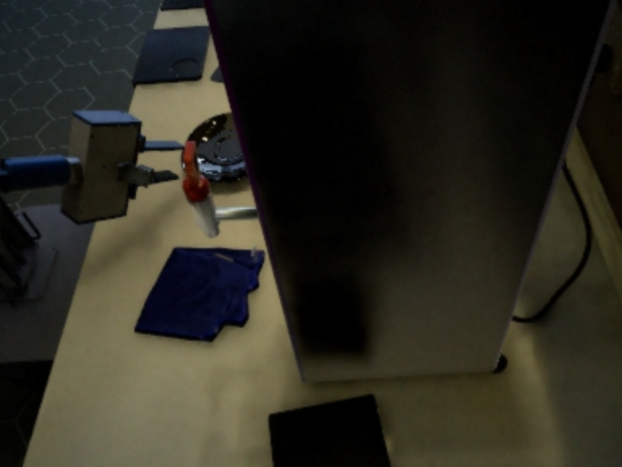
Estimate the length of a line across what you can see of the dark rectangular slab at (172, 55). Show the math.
Actual span ~ 15.0 cm
Edges: (137, 59), (207, 53)
Span in pixels = sqrt((207 - 137)**2 + (59 - 53)**2) = 70 px
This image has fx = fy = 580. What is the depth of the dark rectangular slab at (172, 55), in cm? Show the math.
Depth = focal length * actual span / span in pixels = 580 * 15.0 / 70 = 124.3 cm
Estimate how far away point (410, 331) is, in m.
0.675
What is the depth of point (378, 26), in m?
0.370
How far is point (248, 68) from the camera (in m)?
0.391
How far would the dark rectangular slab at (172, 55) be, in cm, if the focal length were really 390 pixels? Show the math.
Depth = focal length * actual span / span in pixels = 390 * 15.0 / 70 = 83.6 cm
